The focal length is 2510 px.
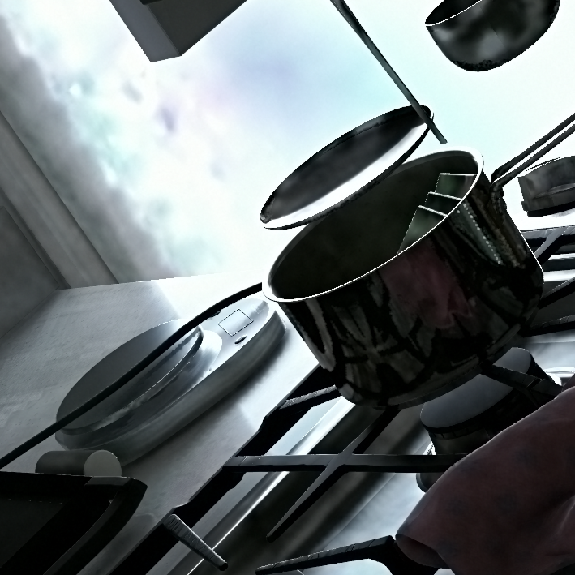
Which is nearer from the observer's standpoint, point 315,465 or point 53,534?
point 315,465

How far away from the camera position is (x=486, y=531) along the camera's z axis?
4.601ft

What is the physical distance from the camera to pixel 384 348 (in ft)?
5.337

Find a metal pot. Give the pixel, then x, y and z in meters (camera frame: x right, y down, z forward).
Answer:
(367, 338), at (0.052, 0.033, 1.626)

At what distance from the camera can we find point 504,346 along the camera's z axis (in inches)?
64.85

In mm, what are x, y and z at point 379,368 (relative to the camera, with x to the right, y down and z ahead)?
(60, 53, 1637)

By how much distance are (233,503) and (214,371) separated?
20.0 cm

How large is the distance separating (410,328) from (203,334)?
1.465 feet

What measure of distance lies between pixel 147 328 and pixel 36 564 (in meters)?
0.414

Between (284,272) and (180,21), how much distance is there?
0.943 metres

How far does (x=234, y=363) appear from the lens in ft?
6.557

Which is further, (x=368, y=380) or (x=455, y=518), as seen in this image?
(x=368, y=380)

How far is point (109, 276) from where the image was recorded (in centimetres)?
255.2

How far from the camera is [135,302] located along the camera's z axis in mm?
2340

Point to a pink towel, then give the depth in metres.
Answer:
(571, 478), 1.424 metres

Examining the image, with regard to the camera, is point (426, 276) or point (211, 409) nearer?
point (426, 276)

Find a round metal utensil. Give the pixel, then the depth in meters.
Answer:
(320, 182), 0.958 meters

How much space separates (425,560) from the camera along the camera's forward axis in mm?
1417

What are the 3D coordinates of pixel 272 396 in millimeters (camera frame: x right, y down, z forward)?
(-12, 84, 1948)

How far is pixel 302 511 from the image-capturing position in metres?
1.629
